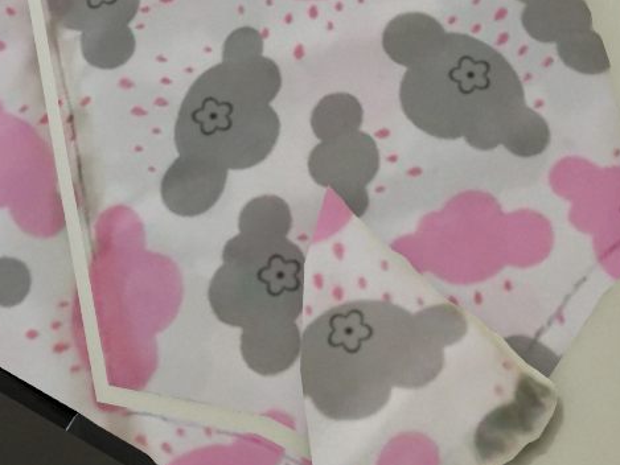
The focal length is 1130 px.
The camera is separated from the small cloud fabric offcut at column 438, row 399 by 37 centimeters.
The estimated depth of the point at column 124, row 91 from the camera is 42 centimeters.
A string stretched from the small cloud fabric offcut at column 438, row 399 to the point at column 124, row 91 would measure 16 centimeters.
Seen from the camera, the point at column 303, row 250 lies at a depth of 40 centimeters.
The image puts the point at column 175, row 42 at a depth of 43 centimeters.
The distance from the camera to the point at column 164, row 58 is 43 centimeters.
